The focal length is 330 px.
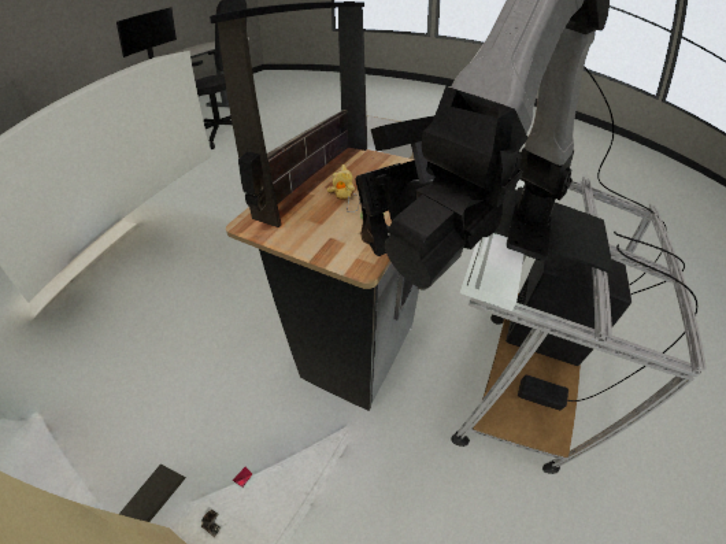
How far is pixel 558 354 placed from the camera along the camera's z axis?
2.697 ft

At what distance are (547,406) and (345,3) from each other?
103.0cm

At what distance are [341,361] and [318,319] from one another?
5.79 inches

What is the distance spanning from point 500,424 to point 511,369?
0.314 meters

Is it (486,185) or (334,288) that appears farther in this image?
(334,288)

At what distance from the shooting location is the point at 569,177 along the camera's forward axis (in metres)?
0.431

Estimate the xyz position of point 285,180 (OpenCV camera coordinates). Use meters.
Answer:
(-0.145, -0.171, 0.593)

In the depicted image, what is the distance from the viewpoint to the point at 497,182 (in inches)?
9.66

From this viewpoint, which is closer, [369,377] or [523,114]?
[523,114]

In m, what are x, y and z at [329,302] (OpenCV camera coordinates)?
(-0.063, 0.057, 0.621)

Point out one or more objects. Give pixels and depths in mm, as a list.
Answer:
- yellow plush toy [343, 176]: 603 mm

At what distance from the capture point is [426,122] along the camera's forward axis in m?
0.331

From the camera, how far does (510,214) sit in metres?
0.551

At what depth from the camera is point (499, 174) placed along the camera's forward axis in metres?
0.239

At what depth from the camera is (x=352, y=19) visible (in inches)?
21.28

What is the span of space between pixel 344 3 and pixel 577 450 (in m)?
1.104

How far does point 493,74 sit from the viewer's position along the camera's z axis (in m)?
0.218

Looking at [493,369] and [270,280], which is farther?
[493,369]
